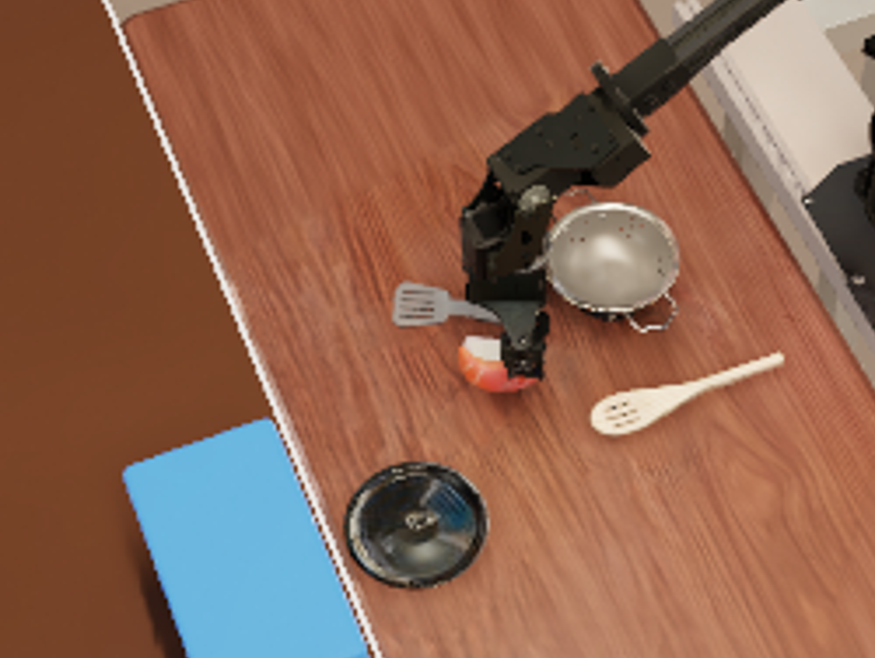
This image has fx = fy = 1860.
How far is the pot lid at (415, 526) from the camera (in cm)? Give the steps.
Physical size: about 9.9 cm
Endpoints: (343, 526), (489, 526)
Size in the image = 489 - 343 = 146 px
Depth = focal length * physical size / size in the image = 1860 * 9.9 / 146 = 126.1 cm
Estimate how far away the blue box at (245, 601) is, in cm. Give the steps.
Physical size: about 9.0 cm
Endpoints: (178, 627), (335, 567)
Size in the image = sqrt((335 - 178)^2 + (627 - 567)^2) = 168 px
Depth = focal length * physical size / size in the image = 1860 * 9.0 / 168 = 99.6 cm
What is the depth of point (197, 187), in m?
1.400
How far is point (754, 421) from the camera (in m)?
1.298
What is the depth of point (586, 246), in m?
1.351
